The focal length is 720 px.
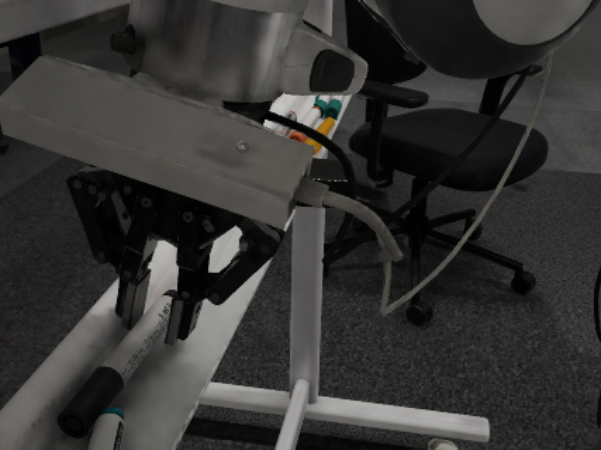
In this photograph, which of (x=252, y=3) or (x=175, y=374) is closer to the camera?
(x=252, y=3)

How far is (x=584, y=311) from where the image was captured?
6.686ft

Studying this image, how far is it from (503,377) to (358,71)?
4.899 feet

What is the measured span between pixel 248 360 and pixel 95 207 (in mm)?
1408

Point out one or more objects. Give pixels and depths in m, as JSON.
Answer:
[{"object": "black capped marker", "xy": [137, 349], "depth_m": 0.437}, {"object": "teal capped marker", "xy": [109, 435], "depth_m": 0.367}]

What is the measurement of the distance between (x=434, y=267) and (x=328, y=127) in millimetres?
1438

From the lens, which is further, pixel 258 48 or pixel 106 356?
pixel 106 356

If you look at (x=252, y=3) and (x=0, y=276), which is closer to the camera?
(x=252, y=3)

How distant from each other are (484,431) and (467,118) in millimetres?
1031

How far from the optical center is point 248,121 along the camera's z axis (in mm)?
323

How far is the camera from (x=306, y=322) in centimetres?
139.5

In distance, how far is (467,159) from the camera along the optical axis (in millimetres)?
1792

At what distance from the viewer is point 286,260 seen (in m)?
2.289

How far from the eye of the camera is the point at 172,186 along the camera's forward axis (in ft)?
1.018

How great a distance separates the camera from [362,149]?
1983 millimetres

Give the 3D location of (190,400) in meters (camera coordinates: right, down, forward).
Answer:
(-0.064, 0.102, 0.418)

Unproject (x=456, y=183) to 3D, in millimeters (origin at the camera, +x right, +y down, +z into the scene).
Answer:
(392, -104, 1797)

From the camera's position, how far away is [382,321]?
6.460 ft
